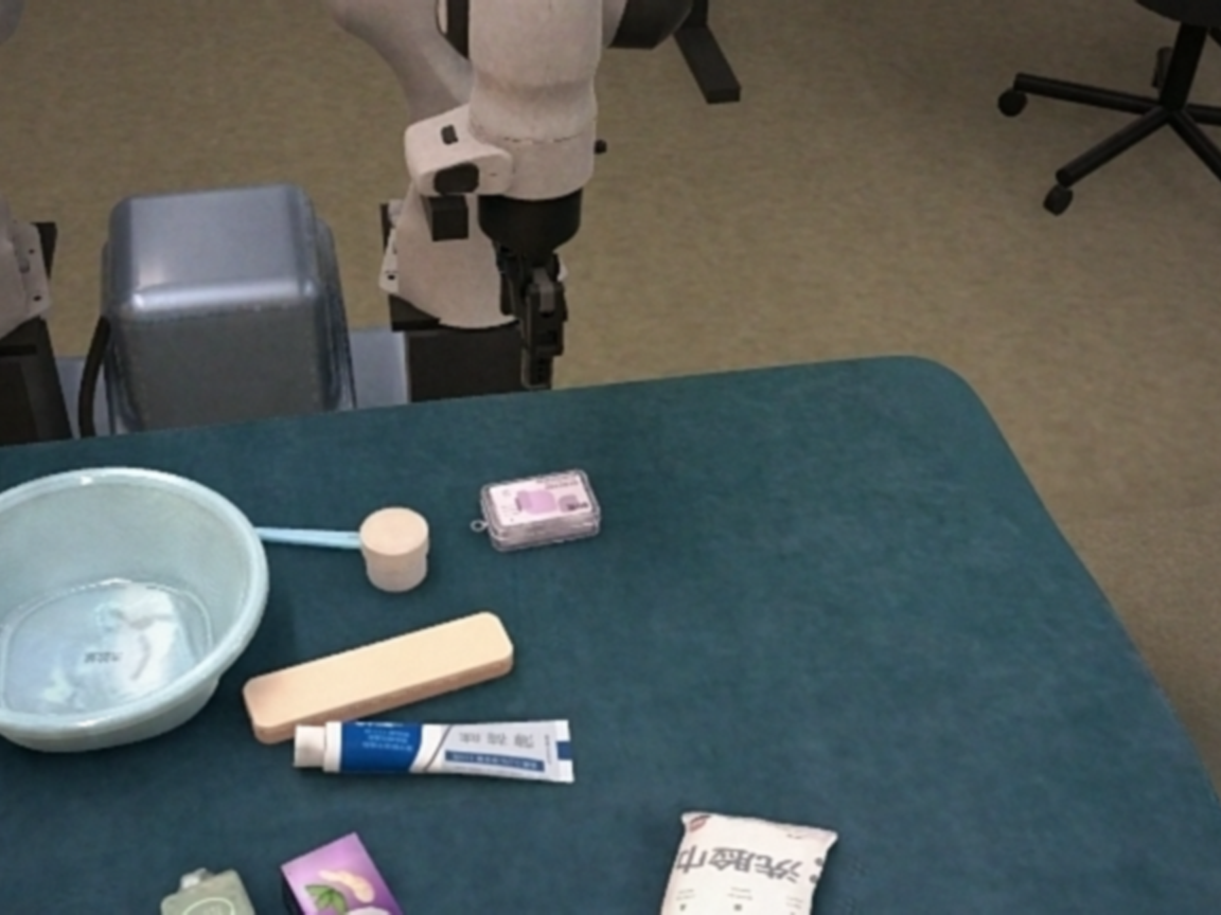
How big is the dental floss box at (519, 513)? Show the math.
True size ≈ 10.6 cm
Opposite edges: (473, 521), (595, 500)
Size in pixels = √((595 - 473)² + (521 - 500)²) = 124 px
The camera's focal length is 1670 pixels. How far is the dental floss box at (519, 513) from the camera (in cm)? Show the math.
Depth = focal length × true size / size in pixels = 1670 × 10.6 / 124 = 142.8 cm
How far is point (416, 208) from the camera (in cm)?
156.2
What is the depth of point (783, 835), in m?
1.15
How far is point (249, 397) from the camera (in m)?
1.67
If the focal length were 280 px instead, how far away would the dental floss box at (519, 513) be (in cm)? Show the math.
Depth = focal length × true size / size in pixels = 280 × 10.6 / 124 = 23.9 cm
